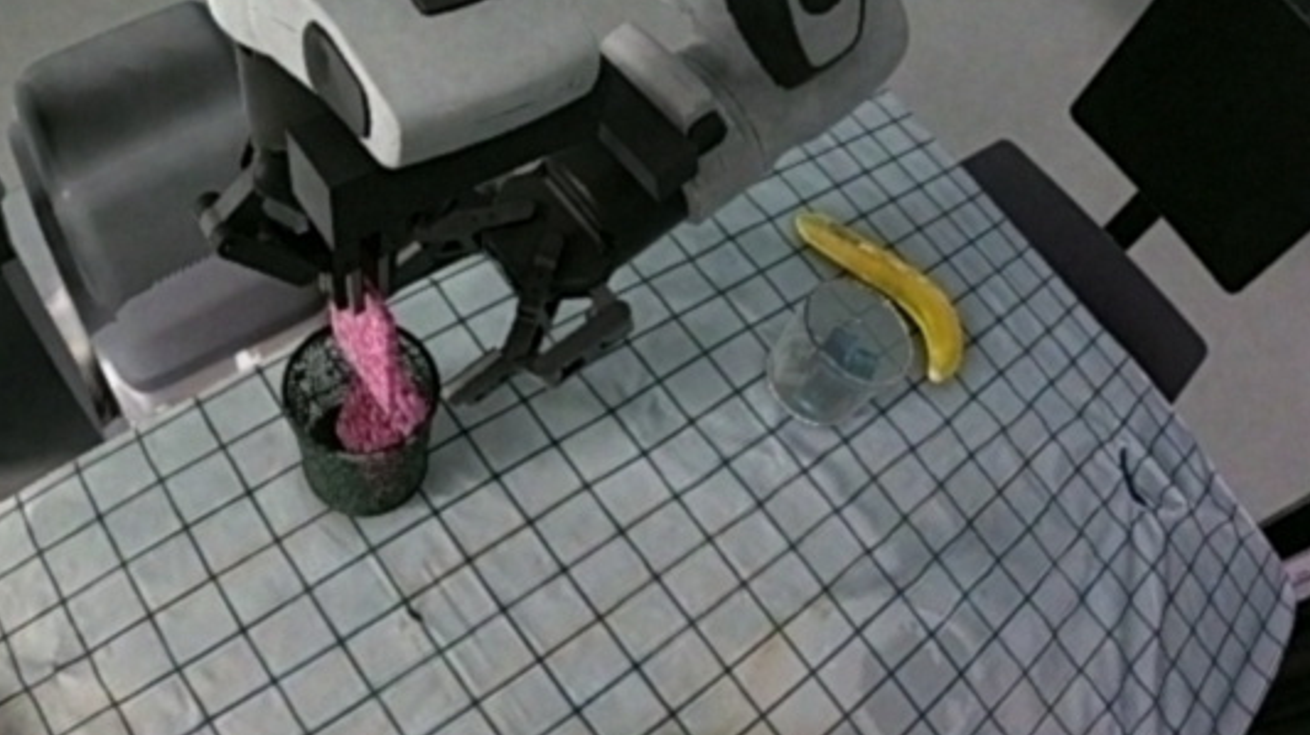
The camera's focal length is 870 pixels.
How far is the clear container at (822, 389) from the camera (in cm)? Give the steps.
Physical size ≈ 7.7 cm
Edge pixels: (776, 340), (847, 417)
Apparent size = √((847 − 776)² + (417 − 340)²) = 105 px
Depth = focal length × physical size / apparent size = 870 × 7.7 / 105 = 63.8 cm
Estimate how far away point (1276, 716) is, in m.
0.79
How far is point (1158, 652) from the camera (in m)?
0.61
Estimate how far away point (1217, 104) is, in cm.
99.4
